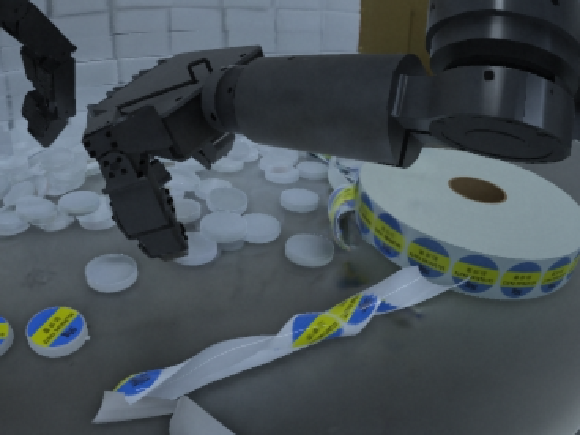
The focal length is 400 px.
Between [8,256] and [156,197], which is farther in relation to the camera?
[8,256]

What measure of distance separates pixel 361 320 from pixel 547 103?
248mm

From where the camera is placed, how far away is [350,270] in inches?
16.21

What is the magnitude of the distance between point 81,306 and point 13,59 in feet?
1.484

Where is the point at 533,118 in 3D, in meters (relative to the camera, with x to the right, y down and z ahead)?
(0.081, -0.028, 0.113)

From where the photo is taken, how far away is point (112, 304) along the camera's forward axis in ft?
1.075

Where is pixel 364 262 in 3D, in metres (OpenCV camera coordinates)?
(0.081, 0.049, 0.426)

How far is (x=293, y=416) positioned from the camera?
254 millimetres

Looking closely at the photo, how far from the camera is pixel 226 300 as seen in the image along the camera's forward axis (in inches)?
13.99

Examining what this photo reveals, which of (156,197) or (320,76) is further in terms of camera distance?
(156,197)

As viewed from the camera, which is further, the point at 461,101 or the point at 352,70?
the point at 352,70

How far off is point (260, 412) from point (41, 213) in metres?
0.334

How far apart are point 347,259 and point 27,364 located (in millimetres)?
322

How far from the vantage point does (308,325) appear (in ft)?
0.995

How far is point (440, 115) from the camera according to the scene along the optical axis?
0.439 ft

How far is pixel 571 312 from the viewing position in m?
0.350

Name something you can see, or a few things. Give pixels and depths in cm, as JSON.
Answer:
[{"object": "bare lid", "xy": [106, 275], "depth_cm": 36.0}]

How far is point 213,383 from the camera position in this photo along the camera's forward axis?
0.271 metres
